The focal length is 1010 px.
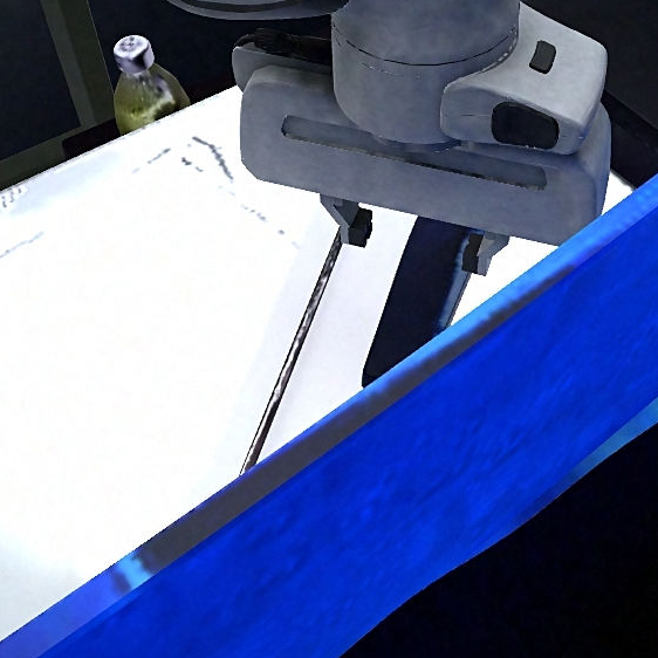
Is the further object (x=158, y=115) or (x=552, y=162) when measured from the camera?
(x=158, y=115)

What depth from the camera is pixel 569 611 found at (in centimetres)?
45.9

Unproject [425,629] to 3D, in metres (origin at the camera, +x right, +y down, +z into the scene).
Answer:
(0.042, 0.132, 0.442)

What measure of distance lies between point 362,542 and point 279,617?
0.046 meters

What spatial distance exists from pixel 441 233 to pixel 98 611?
387 mm

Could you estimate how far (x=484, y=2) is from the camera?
1.432 feet

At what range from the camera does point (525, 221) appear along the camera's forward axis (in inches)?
20.89

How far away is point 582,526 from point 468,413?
11.0 centimetres

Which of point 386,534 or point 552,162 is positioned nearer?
point 386,534

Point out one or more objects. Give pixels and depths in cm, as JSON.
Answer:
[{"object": "long screwdriver", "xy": [310, 312], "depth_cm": 62.8}]

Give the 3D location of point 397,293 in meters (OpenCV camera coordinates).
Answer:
(0.042, -0.022, 0.620)

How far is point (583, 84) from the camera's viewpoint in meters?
0.470

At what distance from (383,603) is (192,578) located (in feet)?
0.547

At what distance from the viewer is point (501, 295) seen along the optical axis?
39.3 cm

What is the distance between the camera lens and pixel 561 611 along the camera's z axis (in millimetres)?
458

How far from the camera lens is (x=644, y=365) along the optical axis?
1.742ft

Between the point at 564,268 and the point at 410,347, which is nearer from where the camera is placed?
the point at 564,268

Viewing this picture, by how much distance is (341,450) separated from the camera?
0.358 meters
